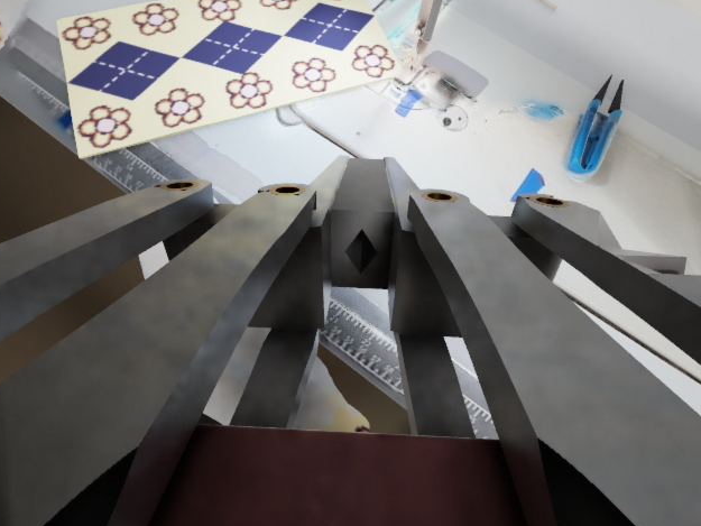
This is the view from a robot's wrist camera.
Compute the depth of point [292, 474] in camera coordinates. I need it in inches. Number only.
0.6
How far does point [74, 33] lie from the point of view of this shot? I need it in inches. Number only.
8.8
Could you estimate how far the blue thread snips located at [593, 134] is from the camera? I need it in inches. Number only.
8.3
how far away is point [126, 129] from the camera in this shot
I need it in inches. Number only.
8.0
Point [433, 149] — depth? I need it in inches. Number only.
8.2
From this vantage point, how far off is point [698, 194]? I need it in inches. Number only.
8.1
